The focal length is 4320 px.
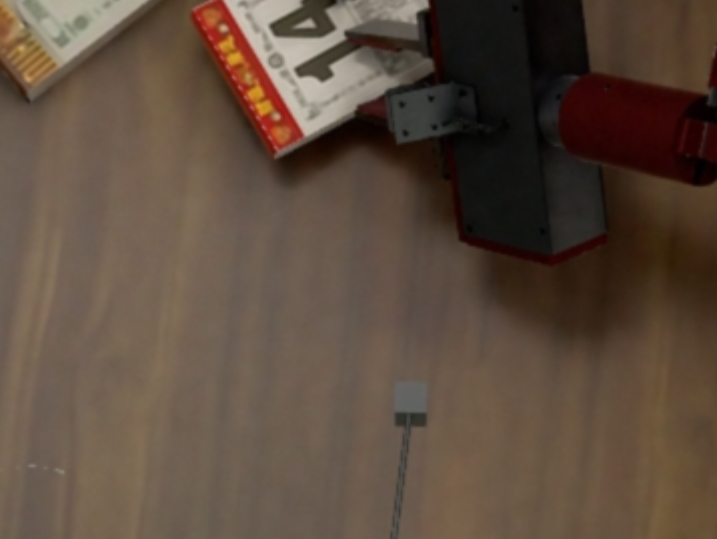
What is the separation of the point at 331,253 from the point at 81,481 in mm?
188

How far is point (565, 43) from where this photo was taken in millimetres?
2237

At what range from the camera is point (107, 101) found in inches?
95.34

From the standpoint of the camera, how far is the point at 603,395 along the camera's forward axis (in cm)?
237.9

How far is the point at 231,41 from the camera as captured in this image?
236.9cm

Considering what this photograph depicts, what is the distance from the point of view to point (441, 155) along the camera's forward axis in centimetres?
230.5

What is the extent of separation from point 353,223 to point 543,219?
0.595ft

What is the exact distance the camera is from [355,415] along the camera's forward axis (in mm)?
2377

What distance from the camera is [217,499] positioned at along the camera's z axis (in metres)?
2.367

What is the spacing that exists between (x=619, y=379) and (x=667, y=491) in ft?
0.222

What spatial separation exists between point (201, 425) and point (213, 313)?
6.4cm

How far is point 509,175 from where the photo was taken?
226.2 centimetres

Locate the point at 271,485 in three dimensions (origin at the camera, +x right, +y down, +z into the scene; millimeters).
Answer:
(-48, 118, 2369)

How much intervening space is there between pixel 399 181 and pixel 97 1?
197 millimetres

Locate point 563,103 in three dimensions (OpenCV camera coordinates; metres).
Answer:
(0.105, -0.085, 2.213)

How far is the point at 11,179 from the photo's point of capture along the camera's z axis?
2.411 meters

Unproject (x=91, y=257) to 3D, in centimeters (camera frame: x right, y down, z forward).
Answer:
(-14.8, -0.7, 240.0)

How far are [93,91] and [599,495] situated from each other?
36.4cm
